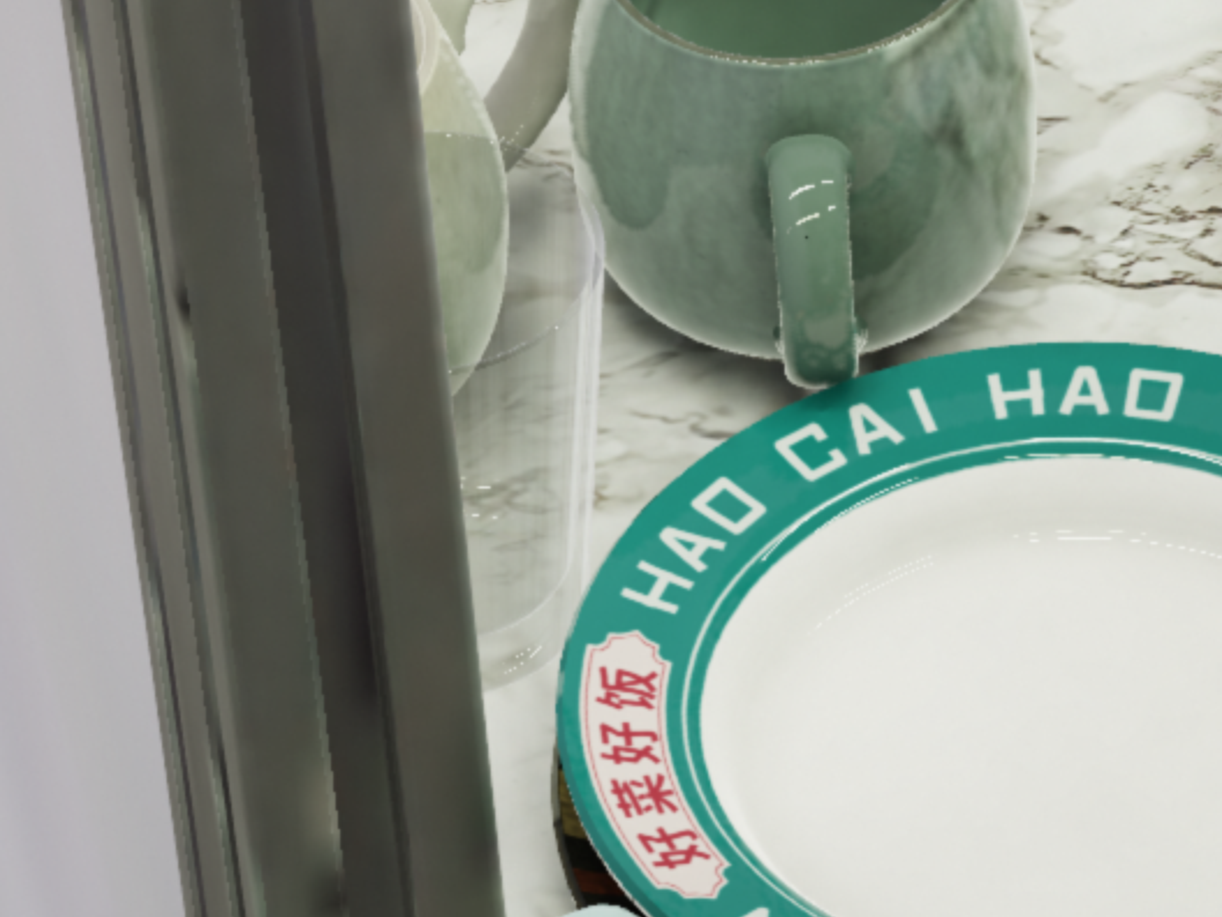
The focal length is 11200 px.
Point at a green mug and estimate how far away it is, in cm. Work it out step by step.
Location: (834, 214)
Endpoints: (567, 107), (1036, 107)
Apparent span = 1036 − 567 = 469 px
True span ≈ 9.8 cm
Distance = focal length × true span ÷ apparent span = 11200 × 9.8 ÷ 469 = 234.0 cm
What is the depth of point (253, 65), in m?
1.24
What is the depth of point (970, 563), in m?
2.28
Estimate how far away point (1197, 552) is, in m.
2.28
